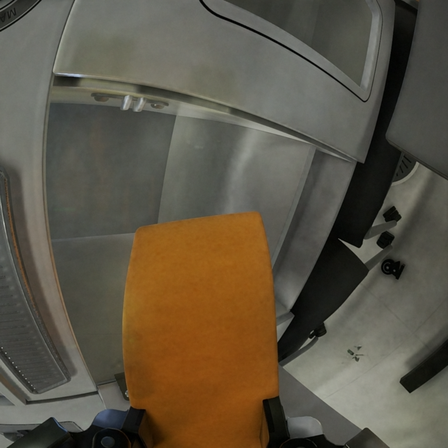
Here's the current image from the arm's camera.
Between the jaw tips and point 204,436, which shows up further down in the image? point 204,436
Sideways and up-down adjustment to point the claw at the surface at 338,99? 10.1 cm to the right, then 16.6 cm up
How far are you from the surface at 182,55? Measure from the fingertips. 14.6 cm
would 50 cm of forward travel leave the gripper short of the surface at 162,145 no
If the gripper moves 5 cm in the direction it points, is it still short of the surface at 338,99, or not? yes
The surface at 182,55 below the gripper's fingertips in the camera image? no
